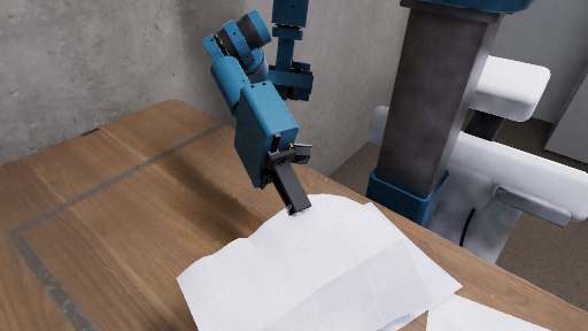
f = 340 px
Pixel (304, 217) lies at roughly 439 mm from the camera.
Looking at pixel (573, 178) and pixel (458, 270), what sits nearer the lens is pixel (458, 270).
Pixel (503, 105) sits 736 mm from the camera.
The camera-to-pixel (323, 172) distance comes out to 2015 mm.
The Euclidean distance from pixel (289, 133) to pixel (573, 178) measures 655 mm.
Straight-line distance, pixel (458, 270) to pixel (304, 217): 292 mm.
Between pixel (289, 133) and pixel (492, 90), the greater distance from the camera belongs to pixel (492, 90).
